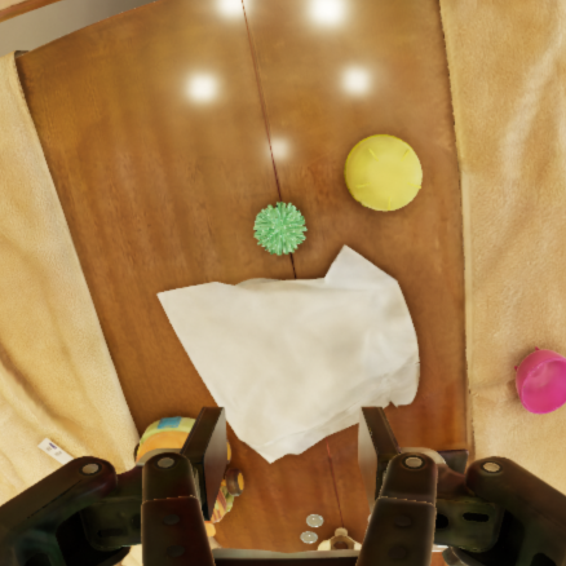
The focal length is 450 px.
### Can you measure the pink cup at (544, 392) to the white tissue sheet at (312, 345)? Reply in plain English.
The distance is about 230 mm.

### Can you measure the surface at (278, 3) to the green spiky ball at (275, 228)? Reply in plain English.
The distance is about 175 mm.

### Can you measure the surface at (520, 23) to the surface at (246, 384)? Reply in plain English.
The distance is about 385 mm.

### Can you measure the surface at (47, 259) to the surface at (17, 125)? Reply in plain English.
The distance is about 123 mm.

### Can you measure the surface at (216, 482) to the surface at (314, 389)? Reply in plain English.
The distance is about 270 mm.

